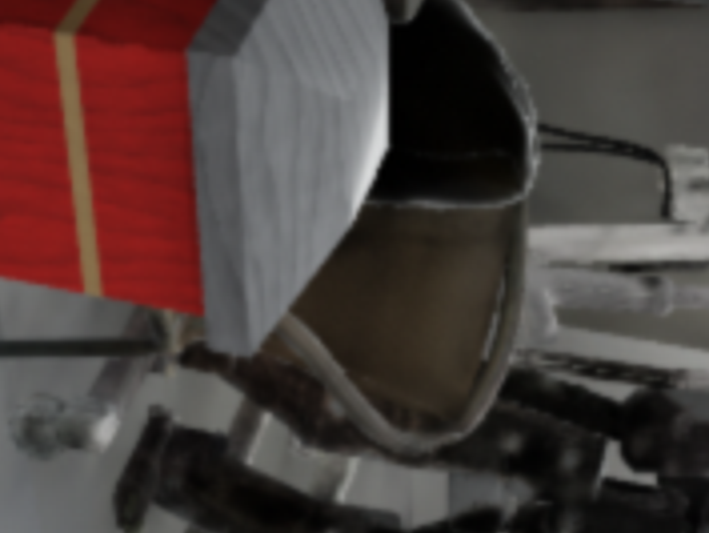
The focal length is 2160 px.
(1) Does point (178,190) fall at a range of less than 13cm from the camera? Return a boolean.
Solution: False
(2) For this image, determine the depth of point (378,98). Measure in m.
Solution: ~0.287m.
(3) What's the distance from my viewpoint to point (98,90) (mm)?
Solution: ~268mm.
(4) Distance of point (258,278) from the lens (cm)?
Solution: ~27.8cm.
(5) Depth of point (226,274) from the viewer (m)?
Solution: ~0.277m.
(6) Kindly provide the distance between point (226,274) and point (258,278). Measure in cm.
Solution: ~0.4cm.
